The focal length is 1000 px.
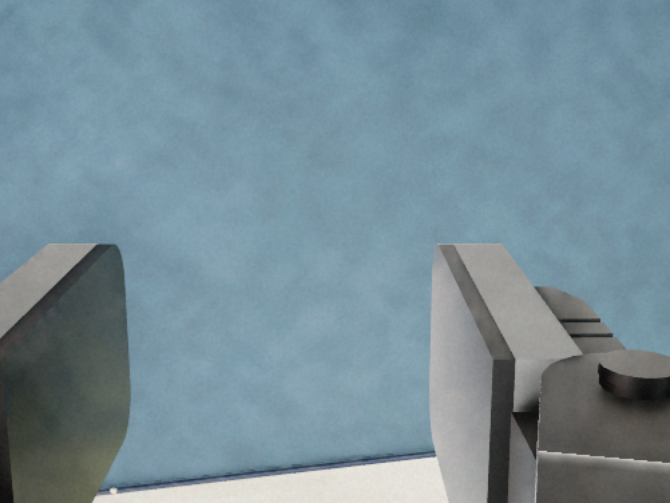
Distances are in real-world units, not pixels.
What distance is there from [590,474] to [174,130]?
24.3cm

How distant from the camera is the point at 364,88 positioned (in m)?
0.272

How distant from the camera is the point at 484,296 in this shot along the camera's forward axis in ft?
0.278

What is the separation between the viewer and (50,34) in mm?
266

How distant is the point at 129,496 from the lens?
11.91 inches

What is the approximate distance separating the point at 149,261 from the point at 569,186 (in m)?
0.121

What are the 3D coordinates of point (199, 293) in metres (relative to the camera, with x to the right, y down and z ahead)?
(-0.039, 0.012, 0.287)

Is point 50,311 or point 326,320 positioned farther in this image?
point 326,320

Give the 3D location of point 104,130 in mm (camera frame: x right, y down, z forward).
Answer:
(-63, -33, 273)

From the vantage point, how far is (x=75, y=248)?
10.1cm

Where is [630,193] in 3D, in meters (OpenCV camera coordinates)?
(0.084, -0.016, 0.282)

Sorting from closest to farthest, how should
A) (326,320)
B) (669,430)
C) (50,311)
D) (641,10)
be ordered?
1. (669,430)
2. (50,311)
3. (641,10)
4. (326,320)

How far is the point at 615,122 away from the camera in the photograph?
27.6 cm

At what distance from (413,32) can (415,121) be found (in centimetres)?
2.4

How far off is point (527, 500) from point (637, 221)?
23.1 centimetres

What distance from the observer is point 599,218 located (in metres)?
0.284

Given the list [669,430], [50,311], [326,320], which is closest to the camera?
[669,430]

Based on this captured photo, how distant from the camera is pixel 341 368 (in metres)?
0.295

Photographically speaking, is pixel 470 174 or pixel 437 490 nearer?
pixel 470 174

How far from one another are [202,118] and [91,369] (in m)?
0.185

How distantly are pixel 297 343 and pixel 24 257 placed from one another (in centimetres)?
8.2

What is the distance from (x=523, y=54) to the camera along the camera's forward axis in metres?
0.270

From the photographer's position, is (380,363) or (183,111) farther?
(380,363)
